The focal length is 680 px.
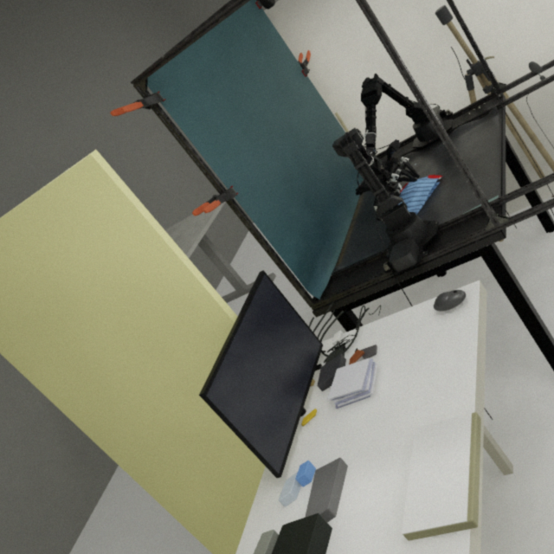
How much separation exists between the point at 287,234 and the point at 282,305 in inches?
18.11

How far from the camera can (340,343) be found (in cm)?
222.8

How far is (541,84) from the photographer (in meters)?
2.83

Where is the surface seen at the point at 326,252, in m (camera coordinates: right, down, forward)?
(0.200, -0.099, 2.726)

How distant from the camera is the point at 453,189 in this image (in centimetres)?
260.0

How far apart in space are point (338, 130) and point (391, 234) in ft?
3.69

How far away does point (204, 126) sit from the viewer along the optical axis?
2.37m

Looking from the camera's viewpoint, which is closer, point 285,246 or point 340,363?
point 340,363

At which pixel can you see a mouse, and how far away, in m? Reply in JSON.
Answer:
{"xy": [447, 299], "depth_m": 1.992}

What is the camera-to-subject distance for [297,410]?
6.610ft

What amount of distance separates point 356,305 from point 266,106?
3.024ft

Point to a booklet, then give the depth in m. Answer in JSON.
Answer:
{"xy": [354, 376], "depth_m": 1.993}

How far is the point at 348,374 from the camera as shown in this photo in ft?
6.63

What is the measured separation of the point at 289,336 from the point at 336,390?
24.3cm

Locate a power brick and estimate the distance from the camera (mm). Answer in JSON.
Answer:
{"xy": [325, 372], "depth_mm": 2126}

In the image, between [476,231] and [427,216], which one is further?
[427,216]

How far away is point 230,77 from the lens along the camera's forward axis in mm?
2653

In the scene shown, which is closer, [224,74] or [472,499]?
[472,499]

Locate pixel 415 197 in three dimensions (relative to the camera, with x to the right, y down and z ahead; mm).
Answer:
(553, -317, 2703)

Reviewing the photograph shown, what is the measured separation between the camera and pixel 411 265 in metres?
2.25
